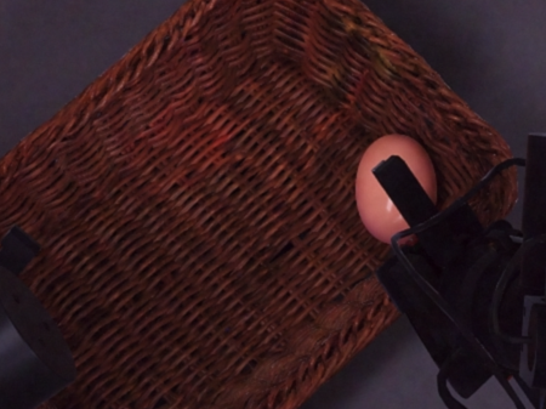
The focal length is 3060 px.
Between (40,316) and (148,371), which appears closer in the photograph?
(40,316)

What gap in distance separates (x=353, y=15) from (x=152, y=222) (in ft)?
0.52

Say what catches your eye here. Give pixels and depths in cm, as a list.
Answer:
- brown wicker basket (55, 214): 159.2 cm

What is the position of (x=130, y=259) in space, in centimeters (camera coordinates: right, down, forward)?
(-7.4, 2.8, 158.9)

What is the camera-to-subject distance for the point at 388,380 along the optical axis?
5.278 ft

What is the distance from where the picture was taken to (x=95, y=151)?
1584 millimetres

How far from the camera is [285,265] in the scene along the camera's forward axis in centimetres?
159.2

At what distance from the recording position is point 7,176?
1.55 metres

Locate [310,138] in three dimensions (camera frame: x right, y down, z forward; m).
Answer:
(0.020, -0.035, 1.620)

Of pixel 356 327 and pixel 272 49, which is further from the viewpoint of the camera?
pixel 272 49

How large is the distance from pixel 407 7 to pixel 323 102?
0.301 feet

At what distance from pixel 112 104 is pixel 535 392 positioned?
270 mm

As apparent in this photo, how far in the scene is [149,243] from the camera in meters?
1.59

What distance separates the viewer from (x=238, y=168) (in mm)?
1608

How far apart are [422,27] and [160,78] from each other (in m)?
0.17

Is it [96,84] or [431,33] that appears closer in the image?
[96,84]

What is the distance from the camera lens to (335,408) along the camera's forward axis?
5.258 ft

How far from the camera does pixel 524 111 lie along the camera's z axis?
1.66 meters
